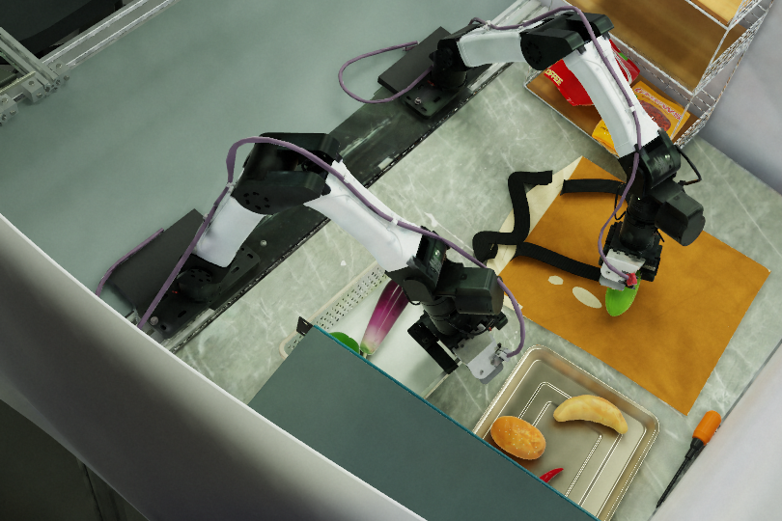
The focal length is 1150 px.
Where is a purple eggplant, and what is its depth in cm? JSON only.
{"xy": [388, 314], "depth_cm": 182.1}
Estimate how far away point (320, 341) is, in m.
1.452
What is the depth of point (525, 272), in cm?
194.6
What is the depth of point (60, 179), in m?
1.894
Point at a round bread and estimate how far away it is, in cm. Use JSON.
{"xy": [506, 434], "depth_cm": 174.5}
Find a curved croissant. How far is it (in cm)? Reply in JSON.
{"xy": [600, 414], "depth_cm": 179.5}
